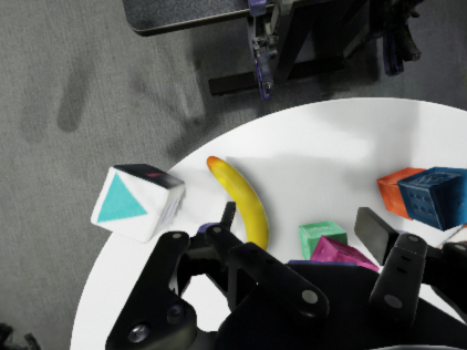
From the fingertips, the nearer of the green block located at [329, 228] and the yellow banana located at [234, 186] is the yellow banana.
In the pointing direction, the distance still to close between the jaws and the white toy cube located at [126, 199] is 3 inches.
The side-to-side move that centers the gripper on the blue block located at [428, 195] is 7 inches right.
